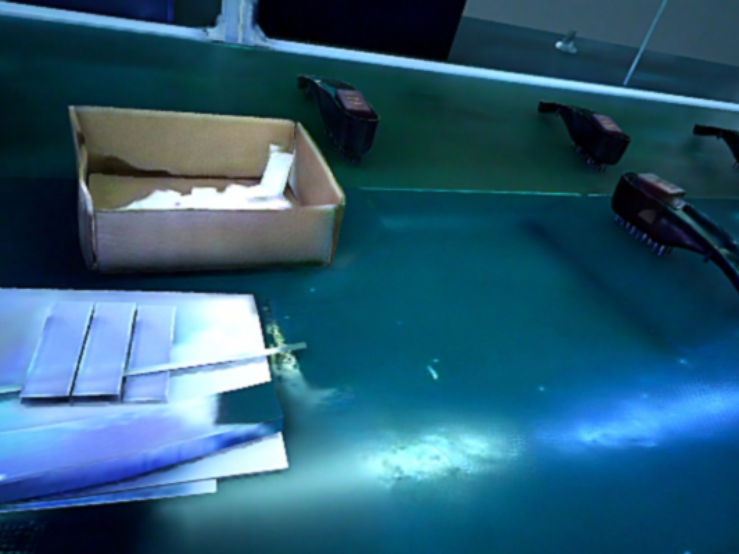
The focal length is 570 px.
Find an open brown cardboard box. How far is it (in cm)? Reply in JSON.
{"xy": [119, 150], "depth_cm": 46.6}
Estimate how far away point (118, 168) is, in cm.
47.1
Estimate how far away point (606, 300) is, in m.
0.51
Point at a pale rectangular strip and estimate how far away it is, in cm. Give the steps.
Pixel: (107, 372)
Endpoints: (84, 345), (126, 353)
Apparent span = √((126 − 84)² + (353 − 345)²) = 43 px
Real span ≈ 2.3 cm
Distance from the camera = focal length × real span / apparent span = 570 × 2.3 / 43 = 30.5 cm
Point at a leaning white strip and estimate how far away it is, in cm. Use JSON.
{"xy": [283, 163], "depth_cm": 51.0}
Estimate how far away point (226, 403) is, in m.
0.32
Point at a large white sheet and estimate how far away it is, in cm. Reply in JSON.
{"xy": [71, 447], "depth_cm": 27.5}
